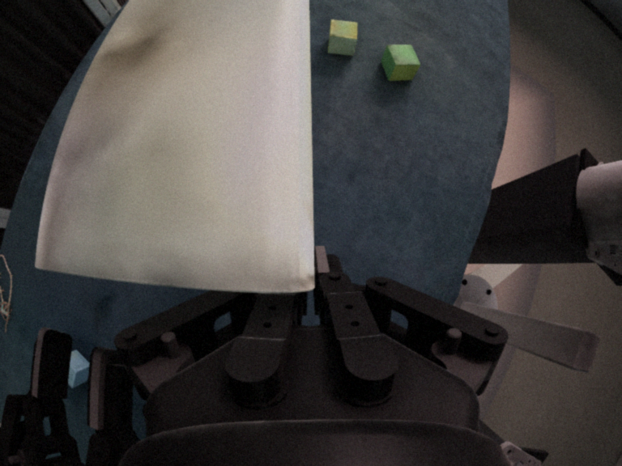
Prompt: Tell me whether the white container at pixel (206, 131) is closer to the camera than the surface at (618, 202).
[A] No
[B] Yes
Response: B

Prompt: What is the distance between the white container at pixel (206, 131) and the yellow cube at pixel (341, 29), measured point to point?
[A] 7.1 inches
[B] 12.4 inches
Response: B

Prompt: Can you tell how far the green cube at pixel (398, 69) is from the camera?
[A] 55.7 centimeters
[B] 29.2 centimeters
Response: B

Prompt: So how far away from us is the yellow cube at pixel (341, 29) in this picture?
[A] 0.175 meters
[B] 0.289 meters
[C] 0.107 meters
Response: B

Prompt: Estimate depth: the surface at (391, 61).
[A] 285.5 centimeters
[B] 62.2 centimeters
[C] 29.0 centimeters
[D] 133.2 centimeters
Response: C

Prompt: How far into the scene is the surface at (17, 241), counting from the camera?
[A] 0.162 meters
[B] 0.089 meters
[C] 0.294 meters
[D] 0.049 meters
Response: C

